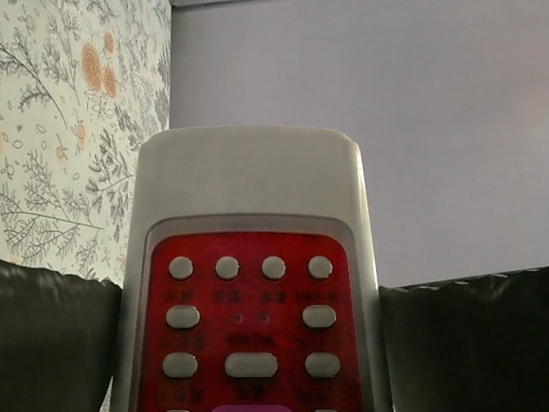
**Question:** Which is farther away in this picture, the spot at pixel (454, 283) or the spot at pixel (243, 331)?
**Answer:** the spot at pixel (243, 331)

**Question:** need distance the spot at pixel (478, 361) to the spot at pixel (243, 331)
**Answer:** approximately 4.5cm

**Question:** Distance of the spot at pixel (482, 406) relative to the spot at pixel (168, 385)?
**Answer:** approximately 5.4cm

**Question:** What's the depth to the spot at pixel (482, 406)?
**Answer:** approximately 6.6cm

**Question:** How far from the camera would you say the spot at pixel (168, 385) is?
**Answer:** approximately 9.0cm

